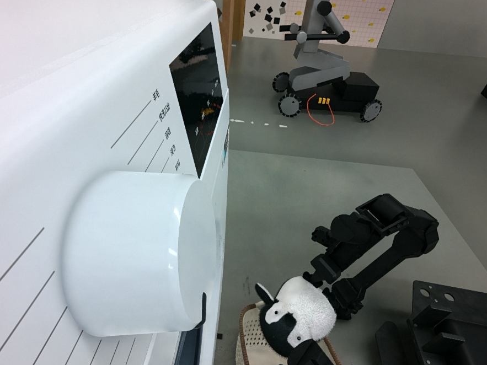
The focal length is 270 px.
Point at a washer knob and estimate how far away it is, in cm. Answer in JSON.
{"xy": [136, 210], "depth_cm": 7.1}
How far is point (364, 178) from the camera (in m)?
1.530
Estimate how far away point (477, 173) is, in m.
1.640
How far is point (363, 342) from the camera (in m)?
0.853
